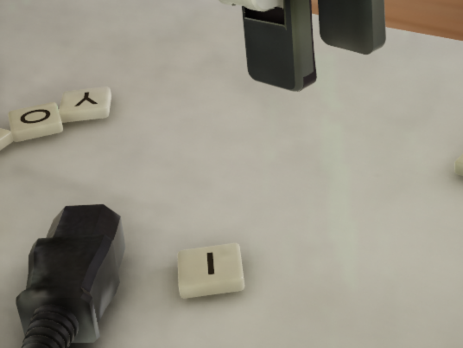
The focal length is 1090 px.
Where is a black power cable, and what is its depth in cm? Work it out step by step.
Pixel: (91, 253)
Endpoints: (28, 266), (116, 291)
Size in pixels = √((116 - 28)² + (291 - 266)²) = 91 px
Physical size ≈ 2.7 cm
Distance = focal length × physical size / size in pixels = 1090 × 2.7 / 91 = 32.3 cm
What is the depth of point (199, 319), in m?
0.30
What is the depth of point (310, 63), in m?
0.30
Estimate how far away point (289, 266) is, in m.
0.32
